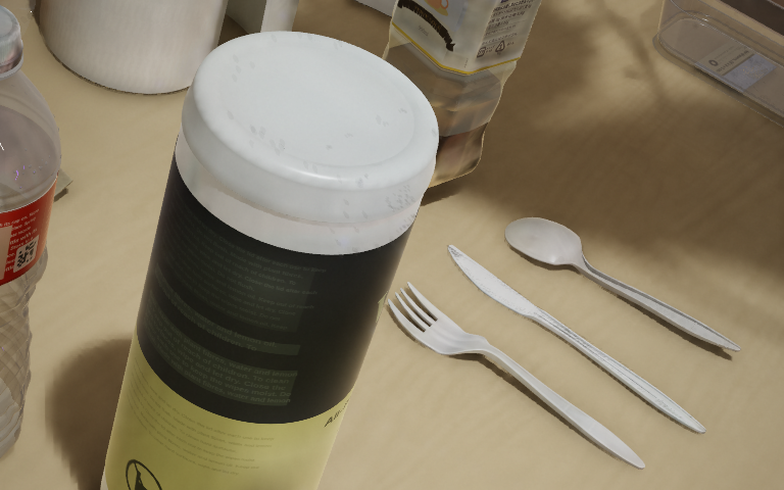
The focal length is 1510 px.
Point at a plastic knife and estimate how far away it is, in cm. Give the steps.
Position in the image: (478, 280)
Endpoints: (453, 259), (705, 432)
Apparent size = sqrt((705 - 453)**2 + (432 - 259)**2) = 306 px
Physical size ~ 15.6 cm
Distance from the camera = focal length * physical size / apparent size = 1510 * 15.6 / 306 = 77.0 cm
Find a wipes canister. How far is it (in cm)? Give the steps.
Position in the image: (251, 383)
Endpoints: (140, 306), (360, 369)
Apparent size = sqrt((360 - 140)**2 + (369 - 306)**2) = 229 px
Physical size ~ 8.1 cm
Distance from the camera = focal length * physical size / apparent size = 1510 * 8.1 / 229 = 53.4 cm
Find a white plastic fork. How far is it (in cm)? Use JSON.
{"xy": [457, 340], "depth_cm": 74.4}
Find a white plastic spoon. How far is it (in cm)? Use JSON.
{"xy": [544, 237], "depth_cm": 81.0}
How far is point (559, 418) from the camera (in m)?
0.72
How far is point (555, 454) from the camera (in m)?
0.71
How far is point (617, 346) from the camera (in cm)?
77.6
